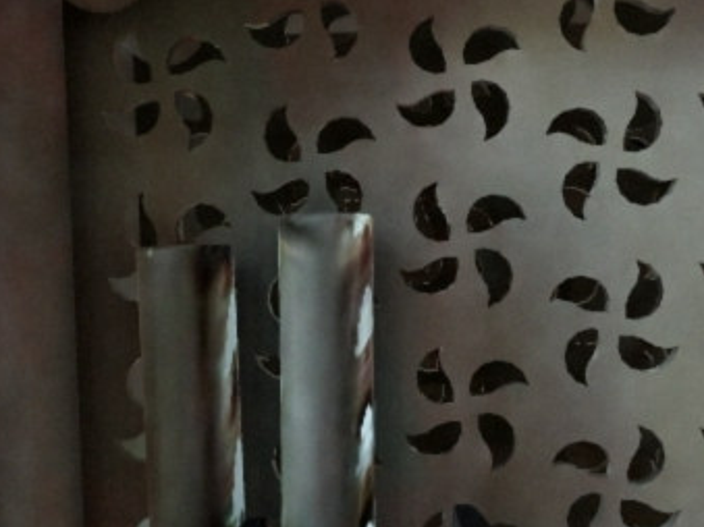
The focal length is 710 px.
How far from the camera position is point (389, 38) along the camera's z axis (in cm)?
12.2

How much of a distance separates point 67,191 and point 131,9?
33 mm

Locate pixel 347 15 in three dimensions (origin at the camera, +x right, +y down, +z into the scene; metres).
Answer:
(-0.001, -0.054, 0.158)

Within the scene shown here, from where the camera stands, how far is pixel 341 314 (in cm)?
10.8

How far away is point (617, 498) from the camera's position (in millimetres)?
121

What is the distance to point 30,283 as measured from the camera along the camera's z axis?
0.358 feet

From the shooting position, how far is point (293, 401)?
0.360 ft

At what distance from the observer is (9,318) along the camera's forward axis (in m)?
0.103

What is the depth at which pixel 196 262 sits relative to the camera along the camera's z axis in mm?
108

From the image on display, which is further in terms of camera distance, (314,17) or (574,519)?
(574,519)

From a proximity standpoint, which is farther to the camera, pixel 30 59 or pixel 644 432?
pixel 644 432

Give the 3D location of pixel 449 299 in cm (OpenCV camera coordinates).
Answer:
(1.7, 0.6, 12.2)

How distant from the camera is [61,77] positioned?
0.402ft

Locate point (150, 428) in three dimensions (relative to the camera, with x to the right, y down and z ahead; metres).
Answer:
(-0.031, 0.026, 0.110)

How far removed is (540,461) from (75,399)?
0.081 metres

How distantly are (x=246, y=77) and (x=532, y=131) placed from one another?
5.0cm

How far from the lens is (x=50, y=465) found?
4.47 inches

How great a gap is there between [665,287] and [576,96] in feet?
0.117

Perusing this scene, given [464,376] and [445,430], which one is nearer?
[464,376]

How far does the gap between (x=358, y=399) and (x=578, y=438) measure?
41mm
